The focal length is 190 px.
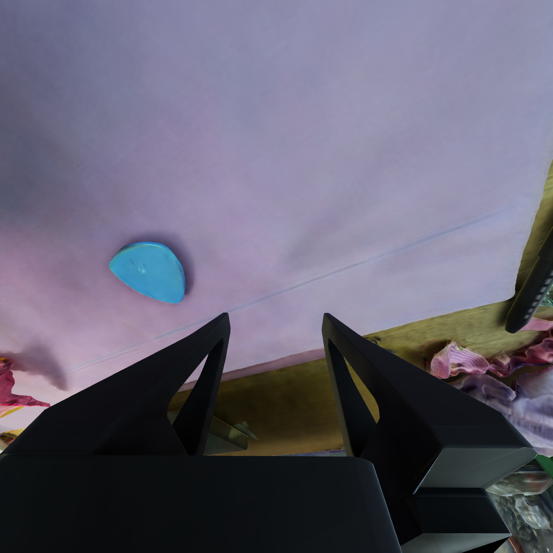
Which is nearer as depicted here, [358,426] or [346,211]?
[358,426]

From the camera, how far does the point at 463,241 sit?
0.113m

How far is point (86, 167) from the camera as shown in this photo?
0.311 ft

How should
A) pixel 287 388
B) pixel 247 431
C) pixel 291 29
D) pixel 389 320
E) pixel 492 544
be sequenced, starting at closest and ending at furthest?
pixel 492 544
pixel 291 29
pixel 389 320
pixel 287 388
pixel 247 431

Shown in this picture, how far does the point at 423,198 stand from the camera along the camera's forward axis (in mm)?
100

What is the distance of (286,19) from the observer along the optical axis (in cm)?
6.8

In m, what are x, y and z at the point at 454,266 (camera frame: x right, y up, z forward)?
(0.118, 0.006, 0.123)

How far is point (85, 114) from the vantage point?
0.083m

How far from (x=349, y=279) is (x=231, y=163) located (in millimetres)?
100

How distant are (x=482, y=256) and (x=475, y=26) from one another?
0.359 ft

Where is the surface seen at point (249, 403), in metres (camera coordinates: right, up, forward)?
(-0.037, -0.176, 0.256)

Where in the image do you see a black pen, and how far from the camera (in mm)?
[532,291], 128 mm

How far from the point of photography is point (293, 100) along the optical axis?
0.260 ft

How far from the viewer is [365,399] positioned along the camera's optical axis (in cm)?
24.5

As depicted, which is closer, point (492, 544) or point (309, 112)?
point (492, 544)

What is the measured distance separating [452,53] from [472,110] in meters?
0.023

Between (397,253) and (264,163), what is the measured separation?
9.6cm

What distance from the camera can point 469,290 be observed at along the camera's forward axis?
0.438 ft
